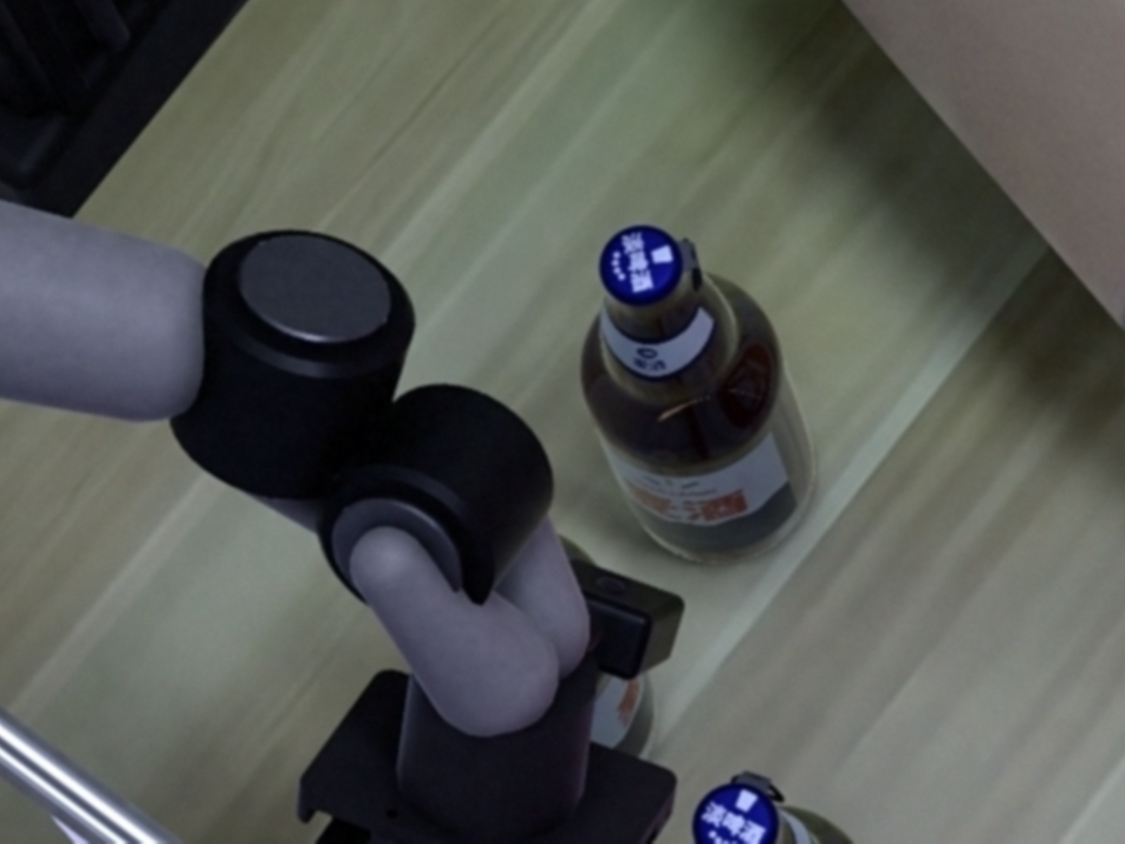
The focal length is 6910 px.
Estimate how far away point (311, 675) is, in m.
2.493
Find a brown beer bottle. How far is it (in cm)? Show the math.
Location: (716, 498)
Edge pixels: (603, 449), (793, 384)
Size in the image = sqrt((793 - 603)^2 + (449 - 384)^2) = 201 px
True size ≈ 7.0 cm
Depth = focal length * true size / size in the image = 6910 * 7.0 / 201 = 240.6 cm
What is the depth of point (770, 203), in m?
2.549
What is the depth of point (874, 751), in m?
2.465
